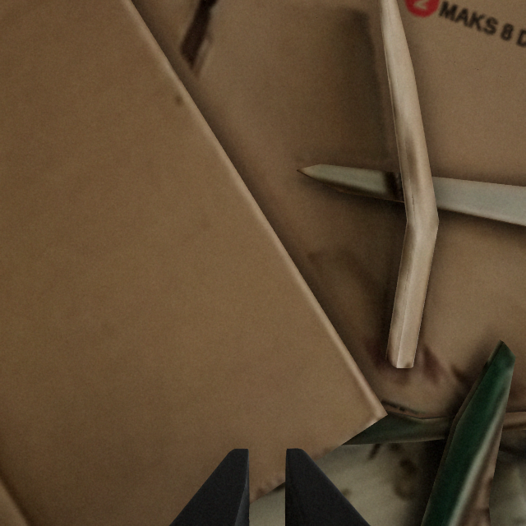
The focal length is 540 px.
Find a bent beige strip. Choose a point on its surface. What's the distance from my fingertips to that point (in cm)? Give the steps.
Where the fingertips would meet: pixel (267, 479), depth ≈ 9.5 cm
Bent beige strip: pixel (404, 96), depth ≈ 11.2 cm
Ahead = object depth - fingertip depth = 11.2 - 9.5 = 1.7 cm
Right of the fingertips ≈ 2.9 cm
Down from the fingertips ≈ -7.3 cm
Straight-line distance = sqrt(ahead^2 + right^2 + down^2) = sqrt(1.7^2 + 2.9^2 + (-7.3)^2) = 8.0 cm
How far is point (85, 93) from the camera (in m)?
0.125
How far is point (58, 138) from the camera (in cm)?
12.6
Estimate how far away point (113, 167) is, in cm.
12.5
